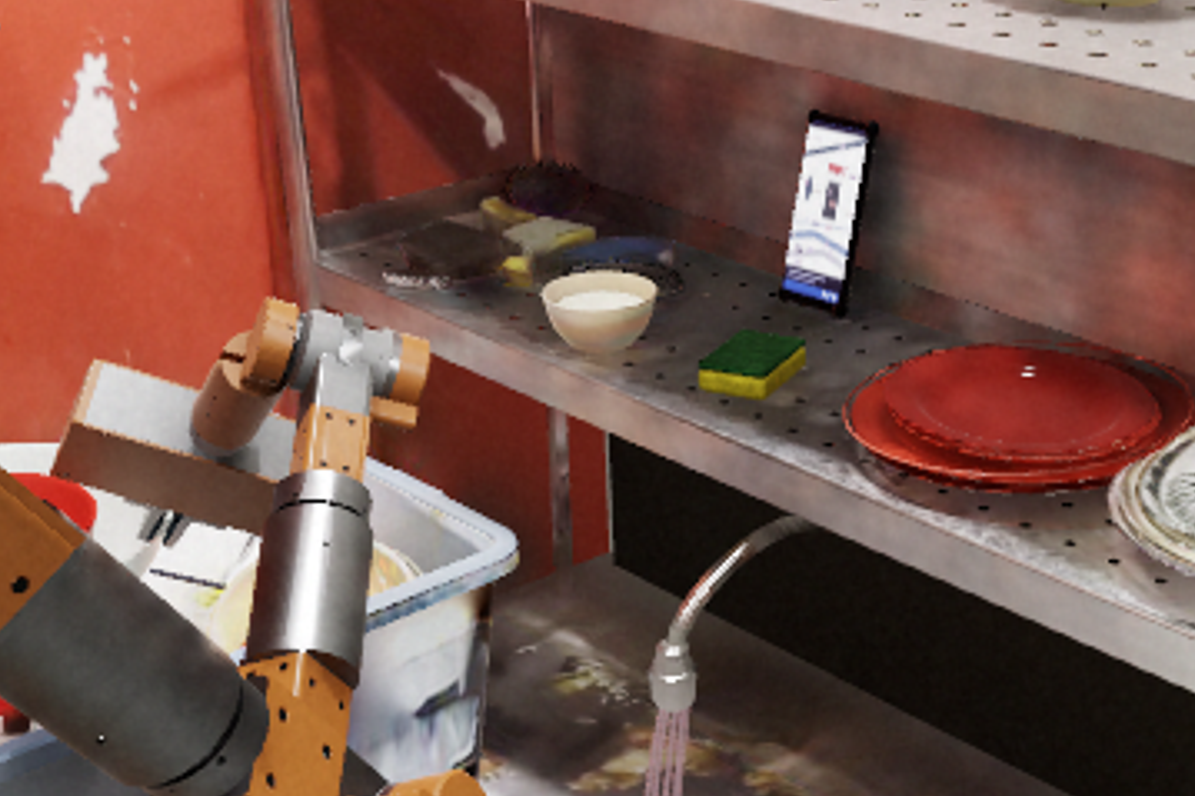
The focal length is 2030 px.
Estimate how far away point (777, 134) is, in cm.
173.0
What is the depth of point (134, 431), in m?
1.19
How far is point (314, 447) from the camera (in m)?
1.07
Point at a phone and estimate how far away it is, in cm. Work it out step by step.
Position in the image: (827, 154)
Edges: (812, 308), (844, 116)
Apparent size = √((844 − 812)² + (308 − 116)²) = 195 px
Physical size ≈ 15.9 cm
Depth = focal length × physical size ÷ apparent size = 2030 × 15.9 ÷ 195 = 165.5 cm
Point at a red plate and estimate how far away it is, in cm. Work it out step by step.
Position in the image: (1033, 381)
Edges: (886, 399), (1154, 399)
Apparent size = 1154 − 886 = 268 px
Physical size ≈ 18.9 cm
Depth = focal length × physical size ÷ apparent size = 2030 × 18.9 ÷ 268 = 143.2 cm
